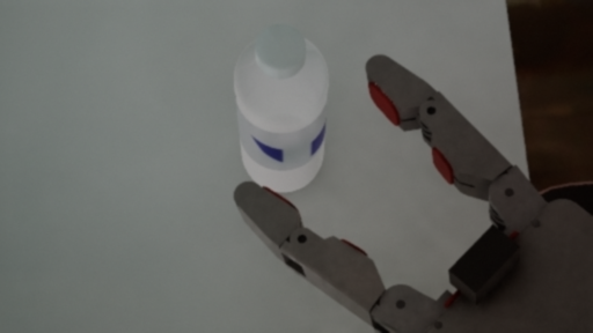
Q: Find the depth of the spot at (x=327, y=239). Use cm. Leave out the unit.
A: 88.2
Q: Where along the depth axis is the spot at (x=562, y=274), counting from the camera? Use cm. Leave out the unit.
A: 84.9
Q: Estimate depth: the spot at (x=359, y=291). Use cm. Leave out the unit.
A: 86.5
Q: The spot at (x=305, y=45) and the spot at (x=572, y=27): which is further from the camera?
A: spot at (x=572, y=27)
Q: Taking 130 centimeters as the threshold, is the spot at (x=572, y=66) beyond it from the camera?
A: Yes.
